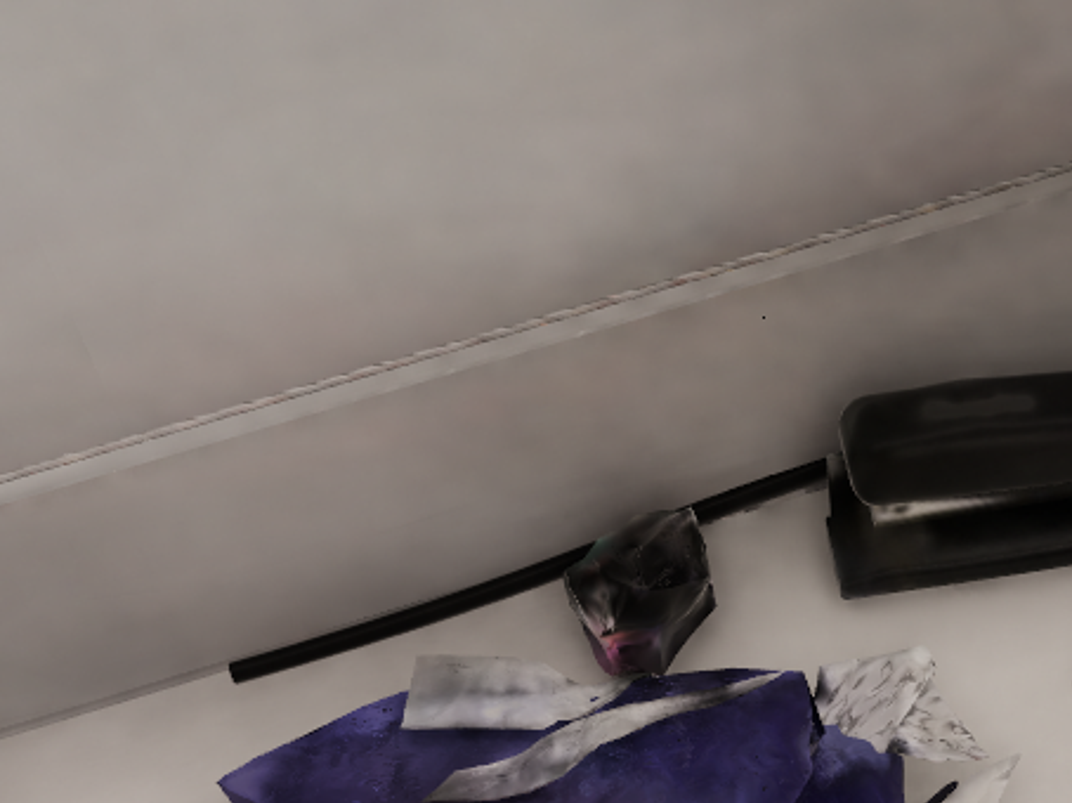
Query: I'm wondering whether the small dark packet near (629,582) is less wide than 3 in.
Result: Yes.
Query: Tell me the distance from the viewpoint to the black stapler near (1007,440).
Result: 20.1 in.
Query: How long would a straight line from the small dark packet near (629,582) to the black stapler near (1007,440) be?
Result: 4.9 in.
